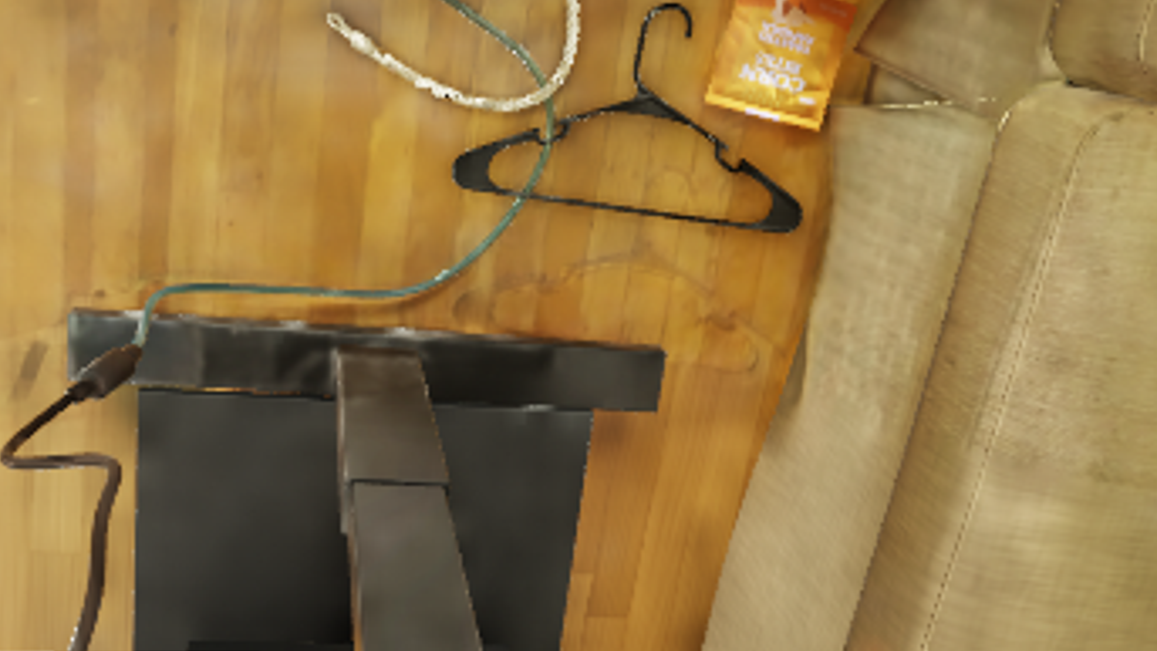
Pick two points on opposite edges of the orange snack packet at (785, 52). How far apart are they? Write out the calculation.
Real size ≈ 13.2 cm
Edges: (725, 34), (836, 69)
Size in pixels = √((836 − 725)² + (69 − 34)²) = 116 px
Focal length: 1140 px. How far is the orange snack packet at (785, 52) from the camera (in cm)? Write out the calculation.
Distance = focal length × real size ÷ size in pixels = 1140 × 13.2 ÷ 116 = 129.7 cm
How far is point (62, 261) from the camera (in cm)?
124.3
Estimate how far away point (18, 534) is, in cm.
133.2
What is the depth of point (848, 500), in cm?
119.7
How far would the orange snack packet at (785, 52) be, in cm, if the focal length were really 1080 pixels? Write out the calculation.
Distance = focal length × real size ÷ size in pixels = 1080 × 13.2 ÷ 116 = 122.9 cm
